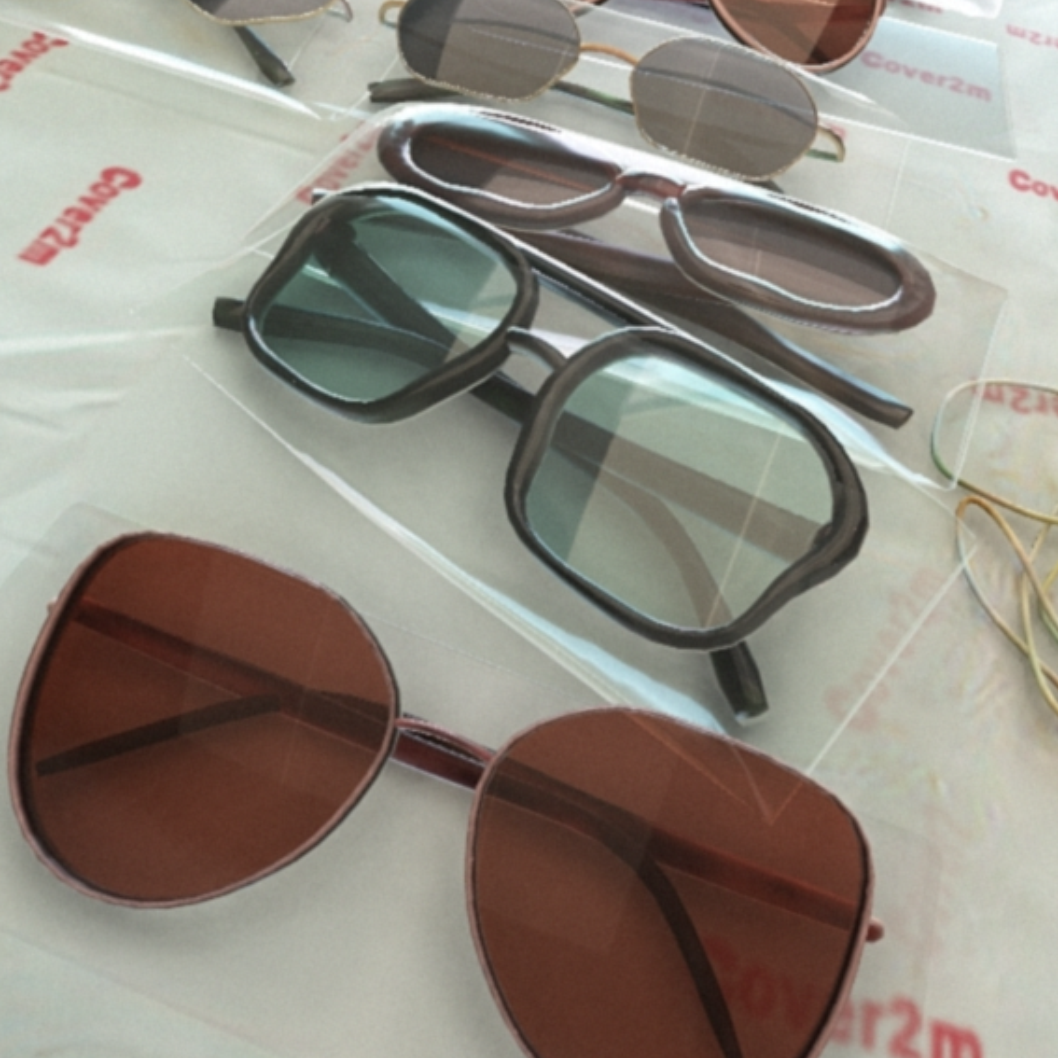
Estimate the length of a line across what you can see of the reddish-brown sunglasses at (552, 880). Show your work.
Actual span ≈ 13.6 cm
Opposite edges: (31, 648), (843, 1010)
Span in the image = √((843 - 31)² + (1010 - 648)²) = 889 px
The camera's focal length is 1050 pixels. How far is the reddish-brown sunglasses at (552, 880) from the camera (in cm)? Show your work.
Depth = focal length × actual span / span in the image = 1050 × 13.6 / 889 = 16.1 cm
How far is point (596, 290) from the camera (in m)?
0.211
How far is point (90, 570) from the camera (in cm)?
17.1
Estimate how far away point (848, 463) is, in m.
0.187
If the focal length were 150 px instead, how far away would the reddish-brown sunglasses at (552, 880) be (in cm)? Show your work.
Depth = focal length × actual span / span in the image = 150 × 13.6 / 889 = 2.3 cm
